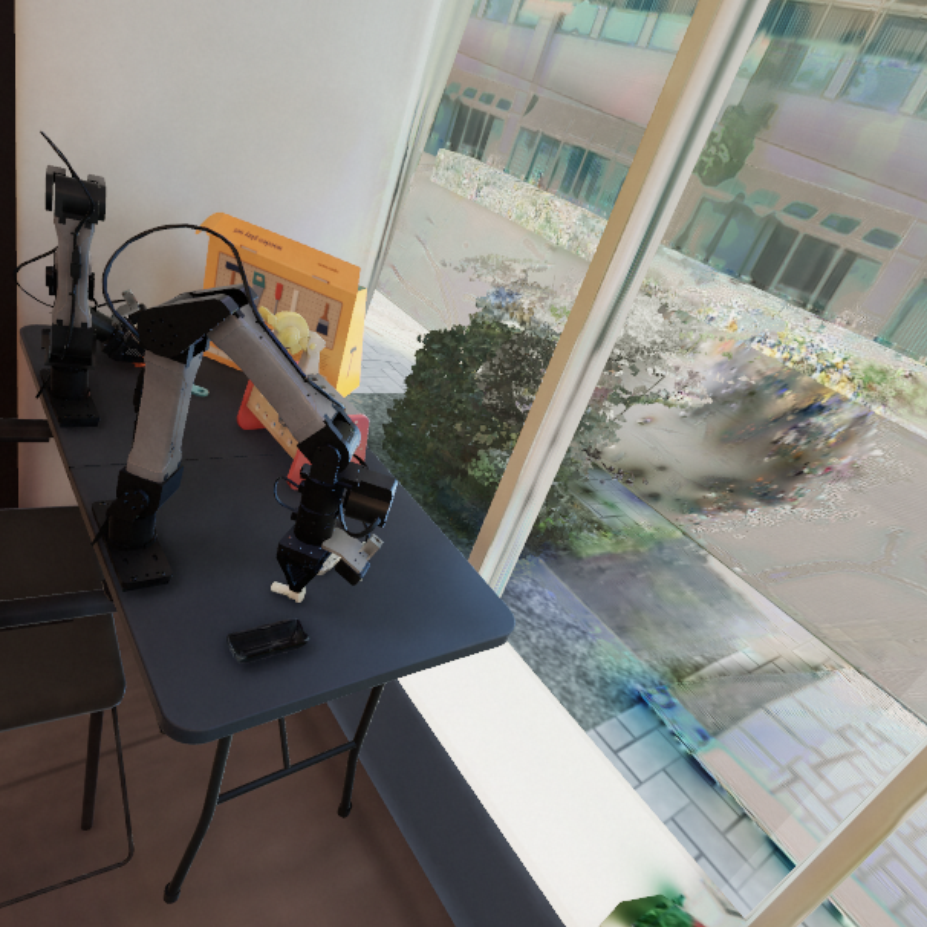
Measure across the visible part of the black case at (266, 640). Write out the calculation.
True span: about 10.4 cm
Edge pixels: (231, 650), (304, 630)
Span in the image = sqrt((304 - 231)^2 + (650 - 630)^2) = 76 px
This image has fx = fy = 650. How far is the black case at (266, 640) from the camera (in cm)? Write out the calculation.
Depth = focal length * true span / span in the image = 650 * 10.4 / 76 = 88.9 cm
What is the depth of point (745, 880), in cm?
174.3
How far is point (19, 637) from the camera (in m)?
1.13
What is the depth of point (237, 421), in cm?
139.6
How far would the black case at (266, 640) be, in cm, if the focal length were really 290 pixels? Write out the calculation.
Depth = focal length * true span / span in the image = 290 * 10.4 / 76 = 39.7 cm
